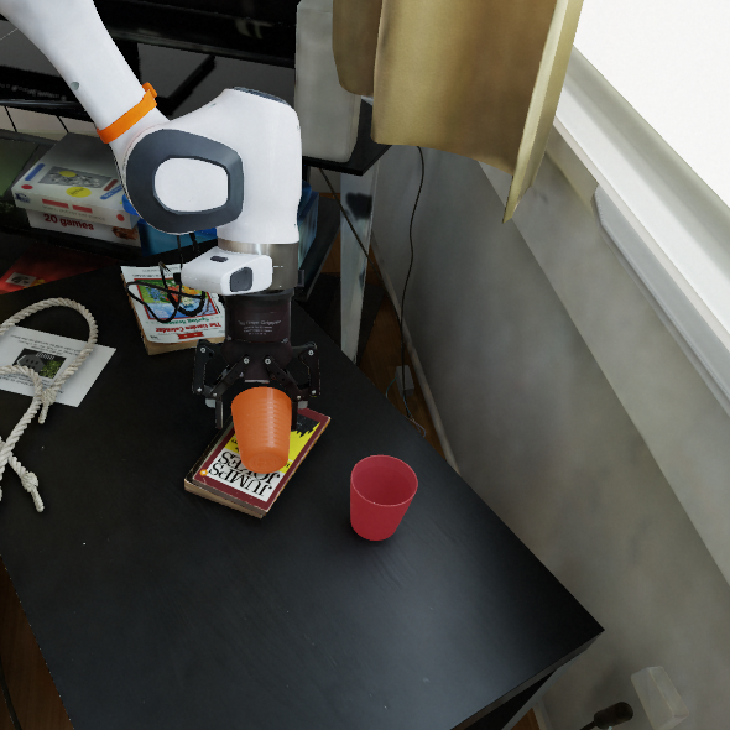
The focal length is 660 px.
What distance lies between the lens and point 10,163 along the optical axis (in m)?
1.54

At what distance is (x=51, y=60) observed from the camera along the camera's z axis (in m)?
0.71

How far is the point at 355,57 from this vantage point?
0.99 meters

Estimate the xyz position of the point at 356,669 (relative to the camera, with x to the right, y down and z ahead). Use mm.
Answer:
(-8, 322, 634)

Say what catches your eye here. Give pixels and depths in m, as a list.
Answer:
- white rope [4, 457]: 0.763 m
- orange cup [254, 421]: 0.770 m

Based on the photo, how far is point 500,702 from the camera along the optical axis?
2.151 ft

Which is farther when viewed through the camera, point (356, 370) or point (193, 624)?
point (356, 370)

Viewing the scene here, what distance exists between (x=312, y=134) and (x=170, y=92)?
0.32 m

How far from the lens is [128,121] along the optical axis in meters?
0.75

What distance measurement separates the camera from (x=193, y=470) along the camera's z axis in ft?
2.59

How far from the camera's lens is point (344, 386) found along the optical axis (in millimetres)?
974

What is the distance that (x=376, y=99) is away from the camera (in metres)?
0.89

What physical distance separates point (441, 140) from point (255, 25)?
1.920ft

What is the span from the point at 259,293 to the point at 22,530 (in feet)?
1.26

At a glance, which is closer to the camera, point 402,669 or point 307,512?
point 402,669

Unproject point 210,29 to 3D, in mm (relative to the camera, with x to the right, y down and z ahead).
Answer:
(-289, -568, 1358)

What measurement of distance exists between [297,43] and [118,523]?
0.82 metres

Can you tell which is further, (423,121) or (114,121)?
(423,121)
